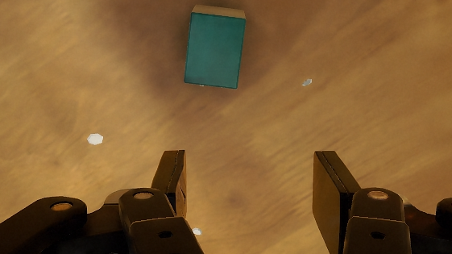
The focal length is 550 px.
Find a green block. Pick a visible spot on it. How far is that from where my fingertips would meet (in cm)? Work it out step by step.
Where the fingertips would meet: pixel (249, 178), depth ≈ 18.2 cm
Green block: pixel (206, 48), depth ≈ 23.5 cm
Forward = object depth - fingertip depth = 23.5 - 18.2 = 5.3 cm
Right of the fingertips ≈ -1.5 cm
Down from the fingertips ≈ -4.6 cm
Distance = sqrt(forward^2 + right^2 + down^2) = sqrt(5.3^2 + (-1.5)^2 + (-4.6)^2) = 7.2 cm
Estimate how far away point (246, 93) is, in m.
0.275
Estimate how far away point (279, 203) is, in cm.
28.8
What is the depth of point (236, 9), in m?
0.264
